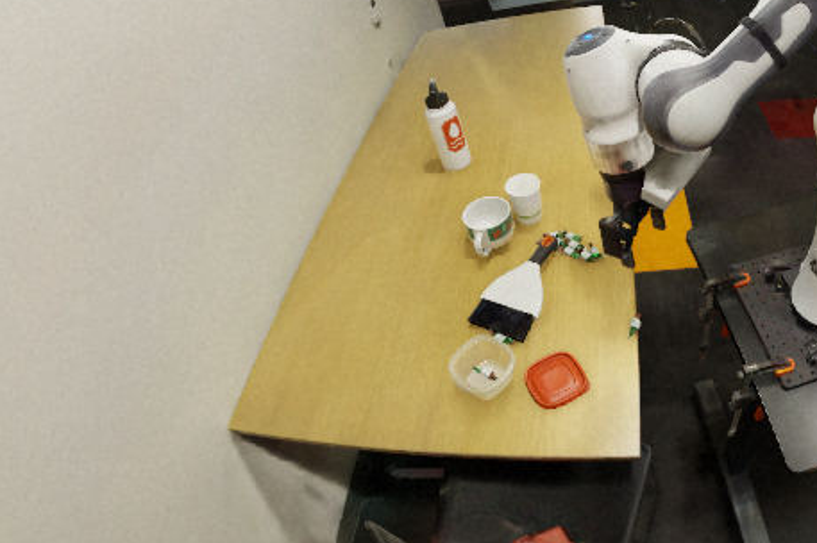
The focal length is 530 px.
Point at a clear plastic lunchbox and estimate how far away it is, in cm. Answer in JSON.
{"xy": [485, 349], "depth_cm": 106.0}
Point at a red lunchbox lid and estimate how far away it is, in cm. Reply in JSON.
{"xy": [549, 384], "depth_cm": 99.5}
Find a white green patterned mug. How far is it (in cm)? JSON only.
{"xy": [481, 218], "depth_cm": 135.8}
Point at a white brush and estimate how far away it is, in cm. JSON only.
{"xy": [510, 300], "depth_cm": 114.1}
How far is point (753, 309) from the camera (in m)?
0.914
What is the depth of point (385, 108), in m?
2.036
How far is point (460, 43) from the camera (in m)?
2.338
